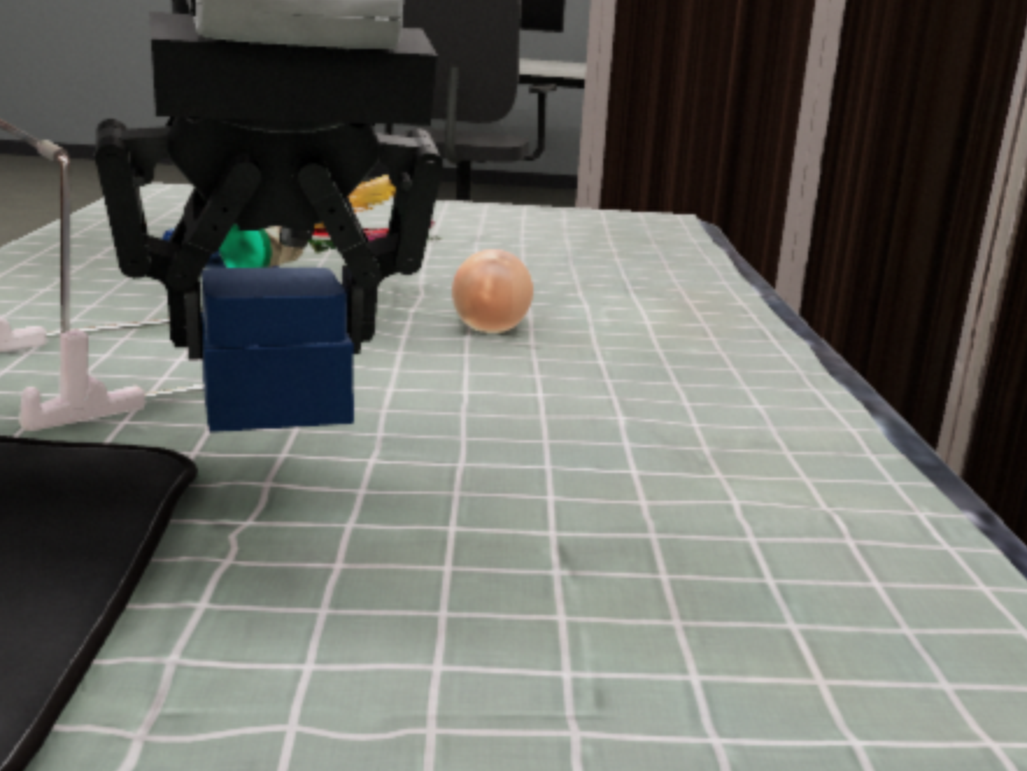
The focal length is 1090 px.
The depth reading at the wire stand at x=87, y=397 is 602 millimetres.
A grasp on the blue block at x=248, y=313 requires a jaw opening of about 64 millimetres.
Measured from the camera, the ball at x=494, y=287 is 799 millimetres away.
